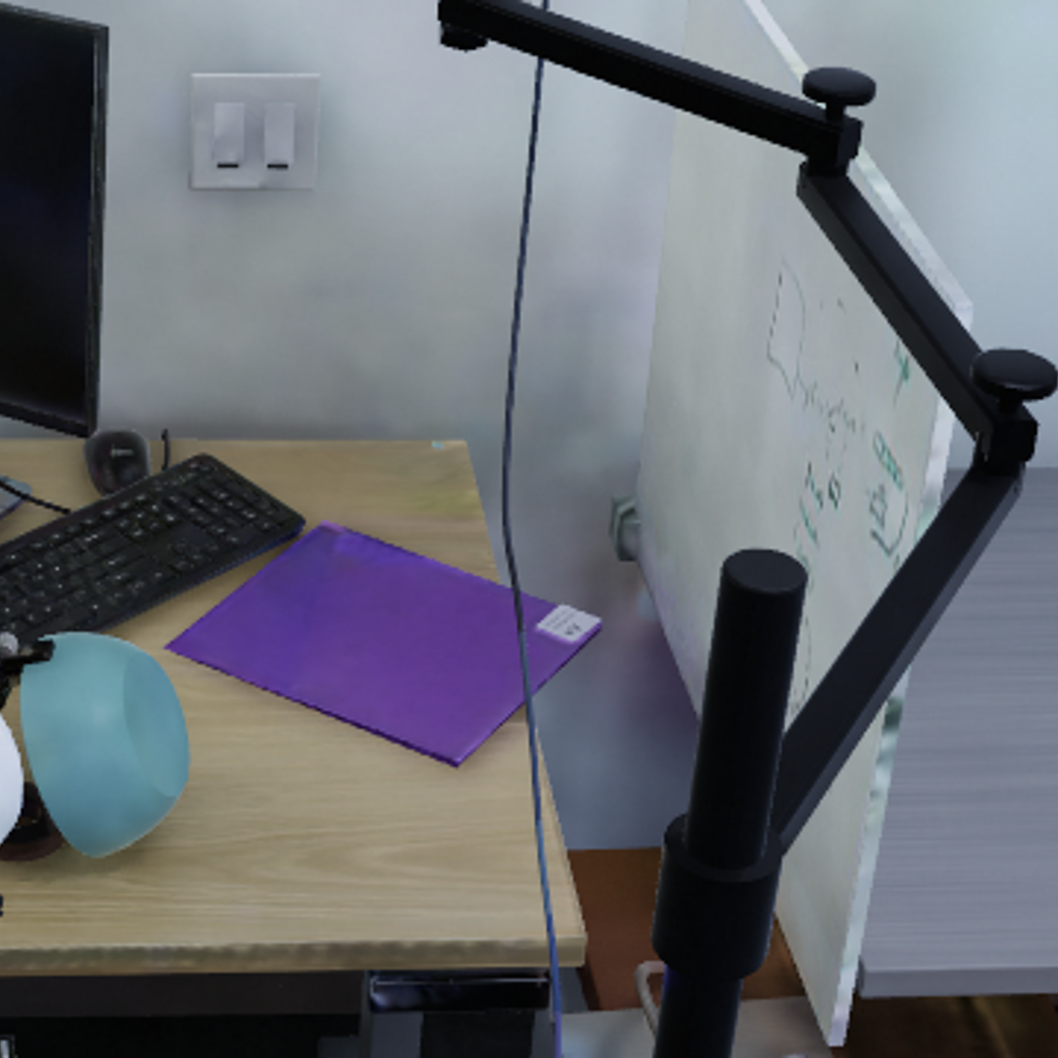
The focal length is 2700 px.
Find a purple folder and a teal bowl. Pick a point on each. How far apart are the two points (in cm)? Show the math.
Purple folder: at (374, 653), depth ≈ 226.4 cm
Teal bowl: at (107, 756), depth ≈ 193.3 cm
Offset across the image ≈ 20.6 cm
Depth offset = 226.4 - 193.3 = 33.1 cm
Distance = √(offset across the image² + depth offset²) = √(20.6² + 33.1²) = 39.0 cm
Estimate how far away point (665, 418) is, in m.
2.469
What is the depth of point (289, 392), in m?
2.629
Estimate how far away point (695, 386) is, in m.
2.360
